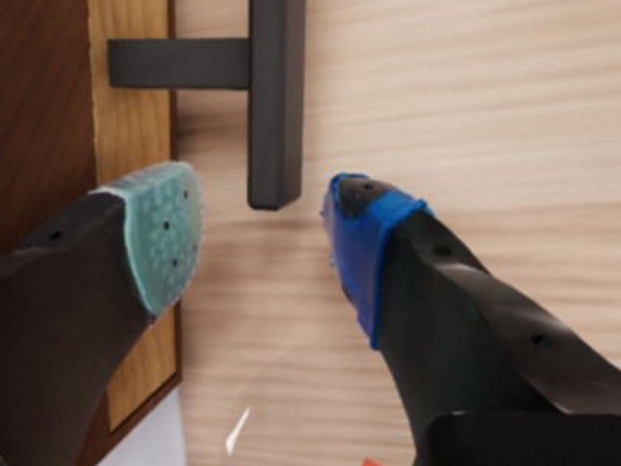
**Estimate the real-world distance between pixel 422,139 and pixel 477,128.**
That's roughly 1.3 cm.

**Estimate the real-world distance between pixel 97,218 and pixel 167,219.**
That's roughly 1.7 cm.

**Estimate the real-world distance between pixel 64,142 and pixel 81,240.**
That's roughly 3.5 cm.

